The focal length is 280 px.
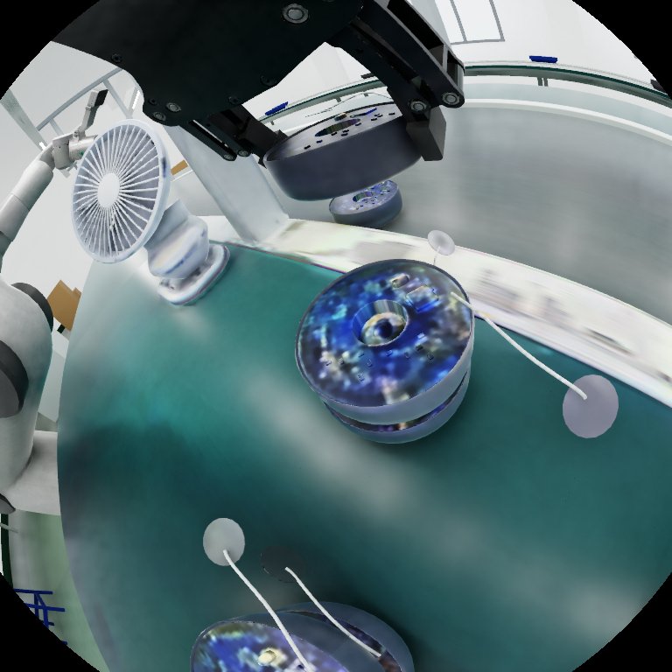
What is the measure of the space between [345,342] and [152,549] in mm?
169

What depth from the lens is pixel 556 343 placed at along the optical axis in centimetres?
10.1

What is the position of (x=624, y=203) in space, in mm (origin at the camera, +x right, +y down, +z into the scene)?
(255, -117, 135)

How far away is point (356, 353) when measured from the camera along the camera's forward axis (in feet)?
0.305

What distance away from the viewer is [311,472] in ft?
0.373

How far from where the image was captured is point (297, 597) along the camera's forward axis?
8.0cm

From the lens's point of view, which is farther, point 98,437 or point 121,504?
point 98,437

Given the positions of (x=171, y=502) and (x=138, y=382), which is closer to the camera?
(x=171, y=502)

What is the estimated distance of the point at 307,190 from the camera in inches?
3.45

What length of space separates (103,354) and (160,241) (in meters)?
0.182

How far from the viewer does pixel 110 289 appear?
19.30 inches

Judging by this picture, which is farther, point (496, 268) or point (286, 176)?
point (496, 268)

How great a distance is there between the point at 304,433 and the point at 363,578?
0.071 m

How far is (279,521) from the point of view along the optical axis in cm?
10.4

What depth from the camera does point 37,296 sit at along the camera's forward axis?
0.218 metres

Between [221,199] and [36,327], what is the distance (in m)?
0.264

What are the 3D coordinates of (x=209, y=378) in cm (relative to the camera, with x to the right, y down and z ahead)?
(-8.5, 2.8, 17.5)
